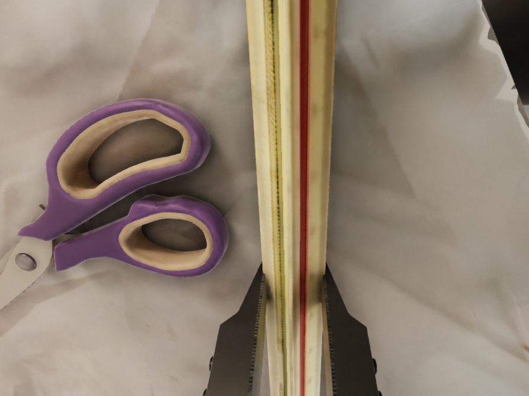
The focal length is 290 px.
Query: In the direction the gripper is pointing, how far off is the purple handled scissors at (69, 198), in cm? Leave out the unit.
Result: 1.2
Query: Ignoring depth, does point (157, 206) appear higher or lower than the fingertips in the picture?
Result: higher
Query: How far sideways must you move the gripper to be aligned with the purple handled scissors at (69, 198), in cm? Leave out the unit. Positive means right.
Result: -9.2
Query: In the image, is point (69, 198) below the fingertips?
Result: no
